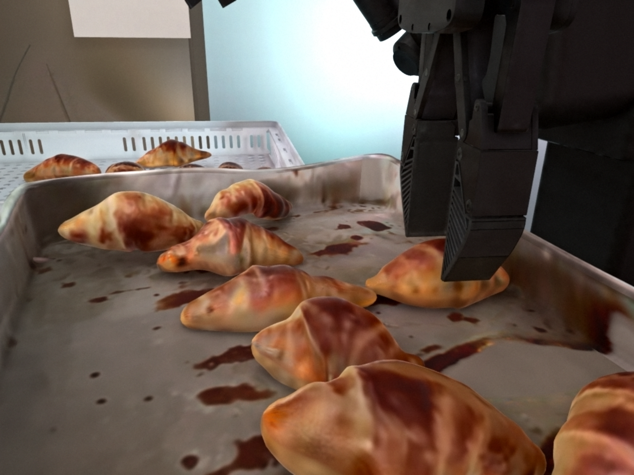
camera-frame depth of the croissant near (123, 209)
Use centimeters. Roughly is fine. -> ~31 cm
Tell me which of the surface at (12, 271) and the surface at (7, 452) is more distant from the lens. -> The surface at (12, 271)
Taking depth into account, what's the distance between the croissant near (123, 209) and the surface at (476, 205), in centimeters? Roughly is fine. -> ~21 cm
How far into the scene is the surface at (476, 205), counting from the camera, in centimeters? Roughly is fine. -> ~22 cm
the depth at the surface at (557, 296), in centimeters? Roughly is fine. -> ~27 cm
